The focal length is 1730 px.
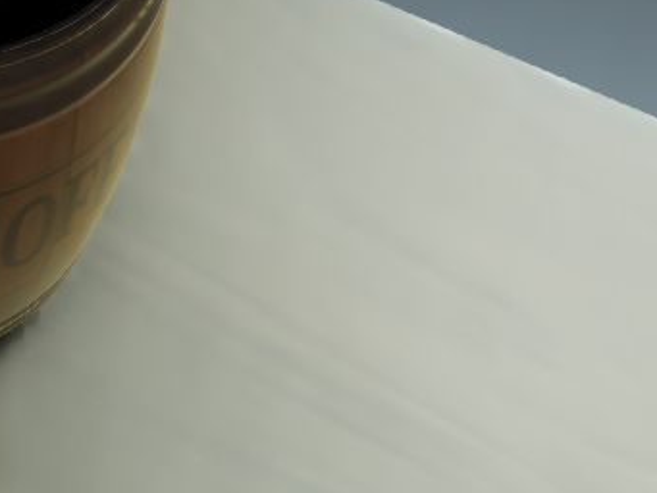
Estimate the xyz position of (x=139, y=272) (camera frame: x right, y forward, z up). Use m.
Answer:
(-0.039, 0.354, -0.005)

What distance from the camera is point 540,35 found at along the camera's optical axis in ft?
2.05

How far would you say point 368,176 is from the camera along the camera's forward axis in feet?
1.25

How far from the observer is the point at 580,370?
0.37m

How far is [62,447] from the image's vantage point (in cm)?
33.2

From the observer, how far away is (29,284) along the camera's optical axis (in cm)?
31.0

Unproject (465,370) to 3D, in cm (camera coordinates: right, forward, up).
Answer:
(2.8, 36.4, -2.6)

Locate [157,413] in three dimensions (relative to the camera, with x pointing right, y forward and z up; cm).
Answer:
(-3.4, 34.1, -3.3)

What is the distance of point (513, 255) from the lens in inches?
14.99

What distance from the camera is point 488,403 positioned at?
0.36m

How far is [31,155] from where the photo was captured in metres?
0.27

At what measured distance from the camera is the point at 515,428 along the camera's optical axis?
1.185ft
